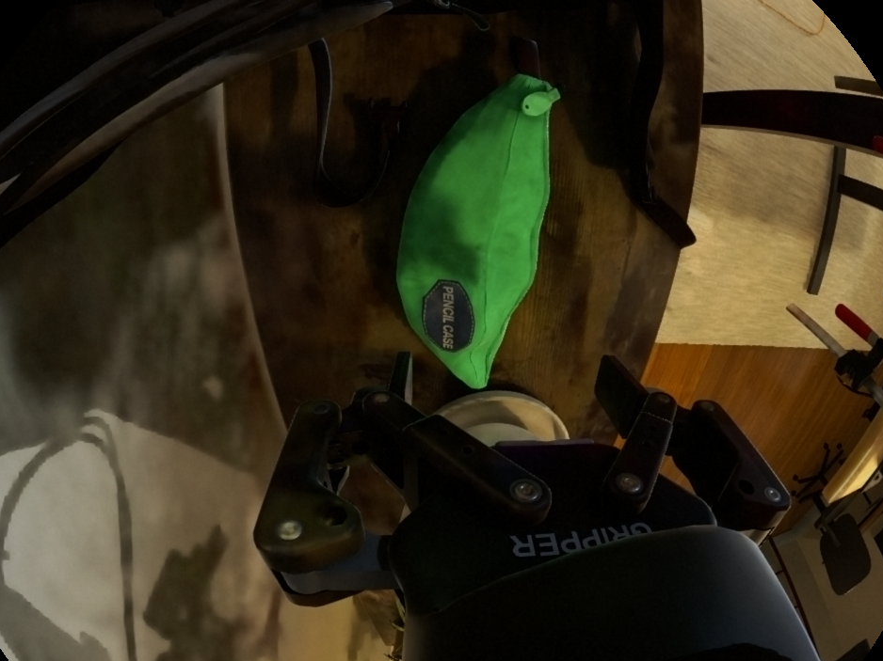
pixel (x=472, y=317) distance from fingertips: 52mm
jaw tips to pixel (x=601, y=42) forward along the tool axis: 80mm
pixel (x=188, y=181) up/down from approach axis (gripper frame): Up 105mm
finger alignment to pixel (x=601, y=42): Right 75mm, up 198mm
